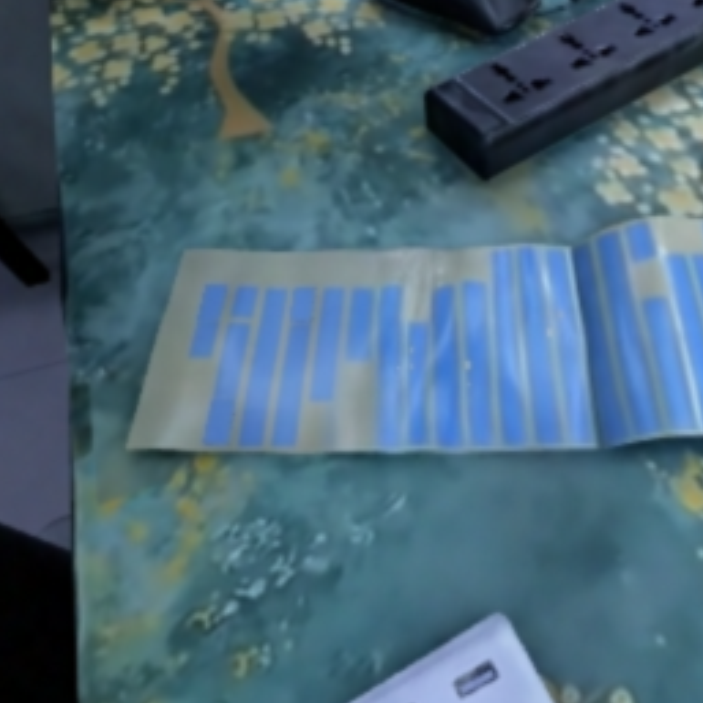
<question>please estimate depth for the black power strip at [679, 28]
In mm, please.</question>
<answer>300 mm.</answer>
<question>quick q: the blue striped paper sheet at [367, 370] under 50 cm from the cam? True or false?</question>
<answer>True.</answer>
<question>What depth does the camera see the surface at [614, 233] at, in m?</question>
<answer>0.24 m.</answer>
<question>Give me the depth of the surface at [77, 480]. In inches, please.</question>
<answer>9 in.</answer>
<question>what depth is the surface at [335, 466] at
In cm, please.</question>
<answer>21 cm.</answer>
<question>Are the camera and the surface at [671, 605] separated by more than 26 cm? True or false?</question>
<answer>False.</answer>
